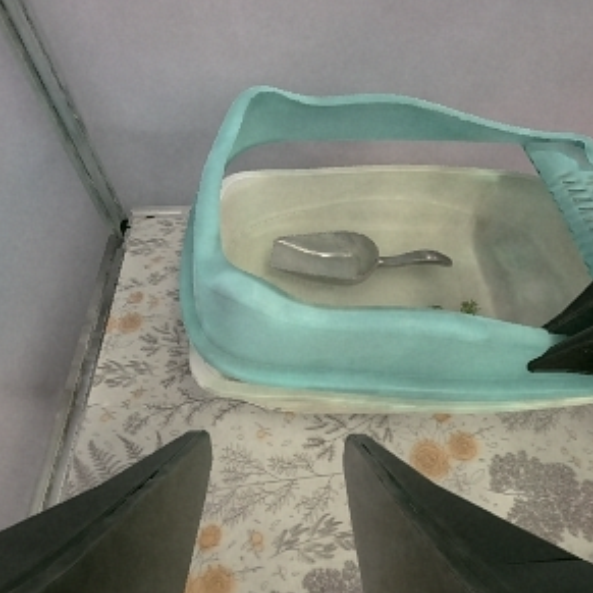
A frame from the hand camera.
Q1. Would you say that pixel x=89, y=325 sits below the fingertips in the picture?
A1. no

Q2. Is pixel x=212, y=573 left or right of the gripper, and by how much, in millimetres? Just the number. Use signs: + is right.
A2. -64

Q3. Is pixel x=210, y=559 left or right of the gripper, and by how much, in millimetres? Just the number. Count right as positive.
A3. -67

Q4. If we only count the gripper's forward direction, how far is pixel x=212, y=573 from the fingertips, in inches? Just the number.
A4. 3.6

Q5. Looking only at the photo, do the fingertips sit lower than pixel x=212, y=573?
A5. no

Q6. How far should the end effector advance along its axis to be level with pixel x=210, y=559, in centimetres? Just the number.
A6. 10.2

